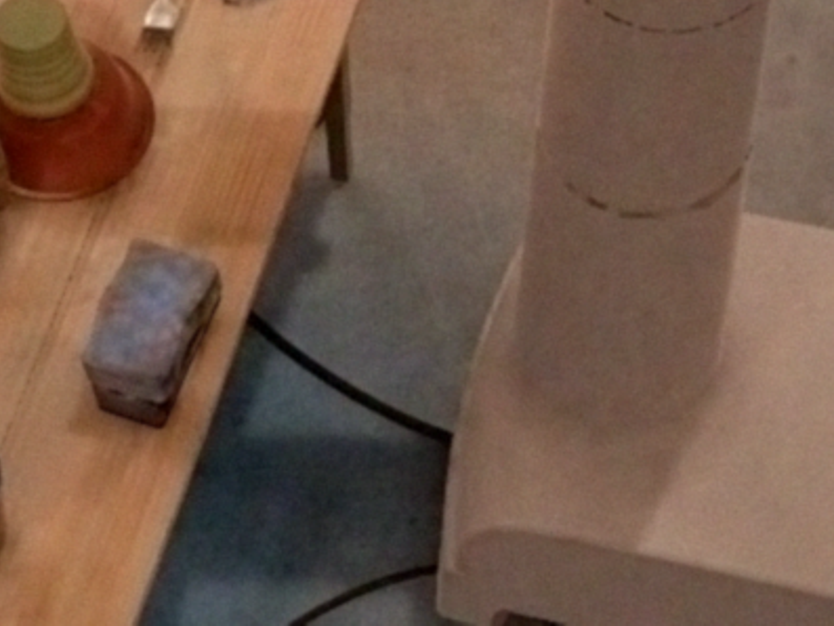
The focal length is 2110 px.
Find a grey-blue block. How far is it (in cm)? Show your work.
Pixel: (152, 288)
Endpoints: (114, 390), (182, 252)
Size in pixels = √((182 − 114)² + (390 − 252)²) = 154 px
Physical size ≈ 11.9 cm
Depth = focal length × physical size / size in pixels = 2110 × 11.9 / 154 = 163.0 cm
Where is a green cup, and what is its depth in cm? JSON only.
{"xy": [26, 78], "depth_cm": 168.1}
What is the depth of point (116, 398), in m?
1.612
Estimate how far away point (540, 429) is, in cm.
178.9
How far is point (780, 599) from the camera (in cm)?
174.8
